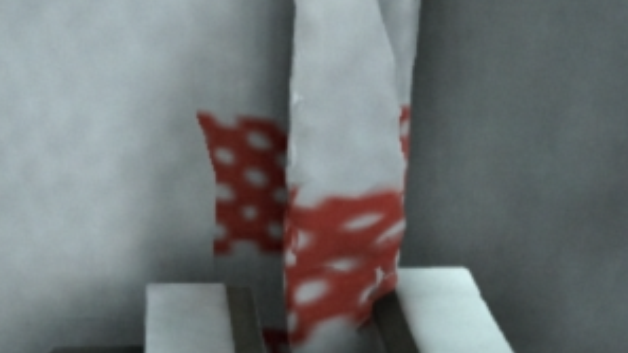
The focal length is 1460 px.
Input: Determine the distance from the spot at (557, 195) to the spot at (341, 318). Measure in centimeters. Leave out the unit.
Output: 2.8
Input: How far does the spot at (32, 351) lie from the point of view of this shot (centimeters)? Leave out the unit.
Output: 9.1
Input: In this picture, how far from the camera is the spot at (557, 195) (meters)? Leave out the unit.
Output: 0.102
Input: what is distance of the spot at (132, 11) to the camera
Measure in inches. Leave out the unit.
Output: 3.4
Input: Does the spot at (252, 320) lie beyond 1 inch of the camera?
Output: yes
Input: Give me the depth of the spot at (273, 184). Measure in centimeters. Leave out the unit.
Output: 9.0
